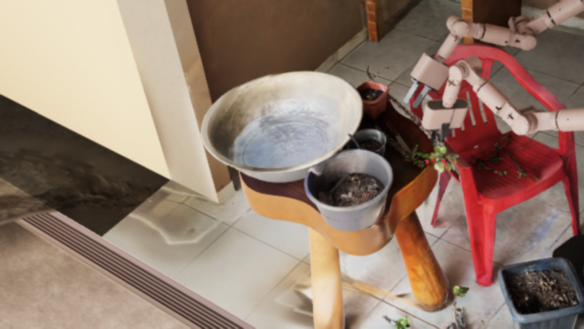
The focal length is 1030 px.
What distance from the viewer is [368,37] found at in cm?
579.4

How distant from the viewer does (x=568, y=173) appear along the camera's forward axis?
4.18 m

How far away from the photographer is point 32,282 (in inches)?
185.85

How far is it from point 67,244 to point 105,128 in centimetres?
69.0

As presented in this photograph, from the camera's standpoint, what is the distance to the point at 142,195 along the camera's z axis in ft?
16.59

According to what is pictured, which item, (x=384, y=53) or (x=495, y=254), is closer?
(x=495, y=254)

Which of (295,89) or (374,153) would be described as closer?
(374,153)

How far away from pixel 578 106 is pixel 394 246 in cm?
128.7

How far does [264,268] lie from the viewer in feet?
14.91

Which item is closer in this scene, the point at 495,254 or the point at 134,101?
the point at 495,254

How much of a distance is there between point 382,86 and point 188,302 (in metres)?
1.31

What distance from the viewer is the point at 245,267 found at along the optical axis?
4566 millimetres

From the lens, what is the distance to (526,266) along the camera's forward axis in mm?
4019

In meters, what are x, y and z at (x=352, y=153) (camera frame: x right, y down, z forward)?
(0.211, -0.040, 3.586)

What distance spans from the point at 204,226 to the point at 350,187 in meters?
1.41

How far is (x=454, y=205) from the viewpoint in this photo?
4673 millimetres

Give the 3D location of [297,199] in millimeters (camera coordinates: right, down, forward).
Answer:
(21, 124, 3650)
